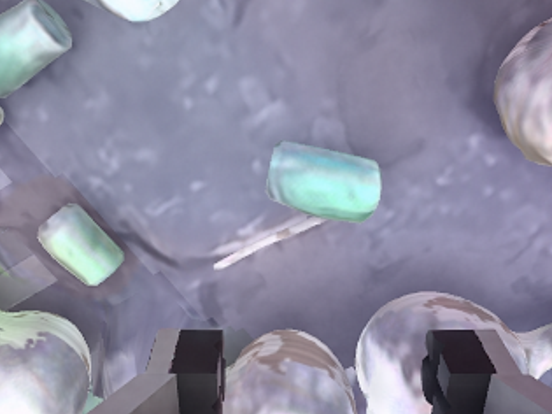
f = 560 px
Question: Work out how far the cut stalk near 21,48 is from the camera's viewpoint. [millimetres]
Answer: I'd say 164 mm.

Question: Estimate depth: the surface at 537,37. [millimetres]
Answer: Around 160 mm.

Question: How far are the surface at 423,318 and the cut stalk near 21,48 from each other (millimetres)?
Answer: Close to 147 mm.

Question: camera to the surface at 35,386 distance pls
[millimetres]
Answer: Approximately 177 mm.

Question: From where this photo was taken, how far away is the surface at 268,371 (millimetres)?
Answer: 174 mm.

